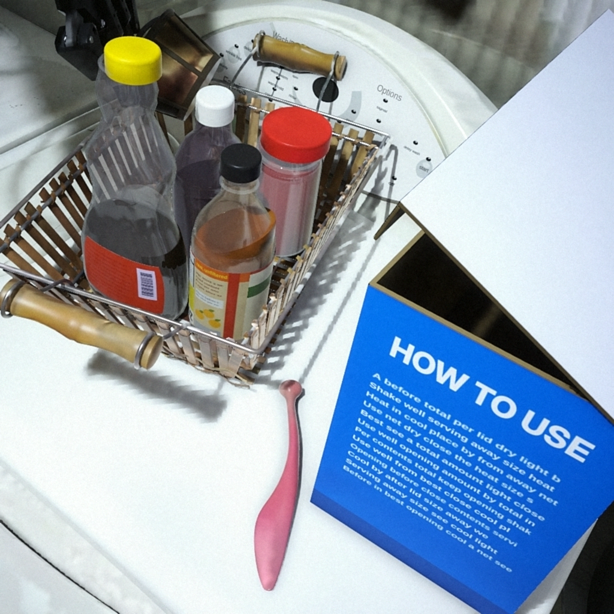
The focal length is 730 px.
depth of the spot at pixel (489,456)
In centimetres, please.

40.8 centimeters

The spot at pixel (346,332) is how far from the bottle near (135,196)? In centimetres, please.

23.4 centimeters

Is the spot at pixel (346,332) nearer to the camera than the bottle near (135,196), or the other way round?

the bottle near (135,196)

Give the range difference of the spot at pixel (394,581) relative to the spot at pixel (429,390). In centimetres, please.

11.5 centimeters

